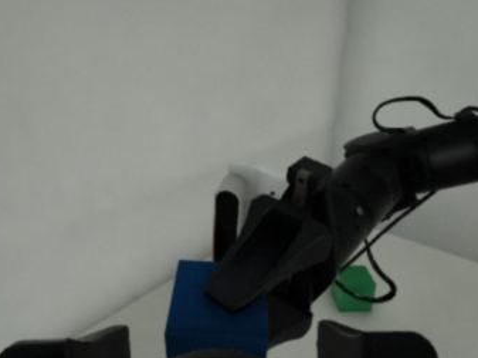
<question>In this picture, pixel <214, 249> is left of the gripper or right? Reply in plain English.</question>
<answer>Relative to the end effector, pixel <214, 249> falls on the left.</answer>
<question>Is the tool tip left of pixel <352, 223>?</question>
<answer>Yep</answer>
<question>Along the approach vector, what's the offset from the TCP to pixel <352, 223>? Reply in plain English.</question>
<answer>Along where the gripper points, the separation between its tips and pixel <352, 223> is 8.7 cm.</answer>
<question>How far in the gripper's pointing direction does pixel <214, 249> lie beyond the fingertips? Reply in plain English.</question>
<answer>Depth-wise, along the approach, pixel <214, 249> lies in front of the fingers by 15.8 cm.</answer>
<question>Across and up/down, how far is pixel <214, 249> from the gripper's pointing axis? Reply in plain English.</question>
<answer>The in-plane displacement from the gripper axis to pixel <214, 249> amounts to 1.2 cm to the left and 2.5 cm up.</answer>
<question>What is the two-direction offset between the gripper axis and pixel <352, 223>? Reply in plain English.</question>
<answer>In the gripper frame, pointing the fingers straight at pixel <352, 223> calls for a shift of 8.6 cm to the right and 5.2 cm up.</answer>
